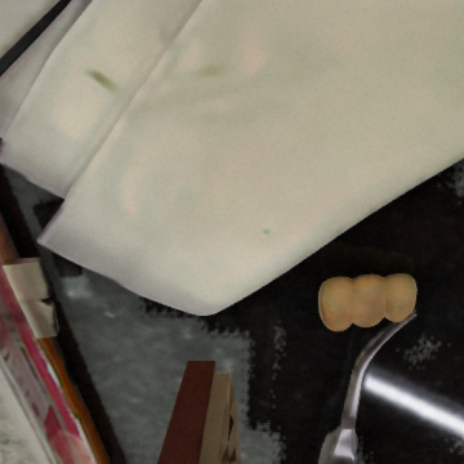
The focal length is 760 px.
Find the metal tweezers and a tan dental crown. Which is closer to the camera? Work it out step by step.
Metal tweezers: at (346, 438), depth ≈ 17.5 cm
Tan dental crown: at (365, 295), depth ≈ 14.7 cm
Compare the depths: 14.7 < 17.5
Closer: tan dental crown
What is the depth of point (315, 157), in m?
0.12
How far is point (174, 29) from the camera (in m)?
0.11
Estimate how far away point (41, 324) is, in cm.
14.9
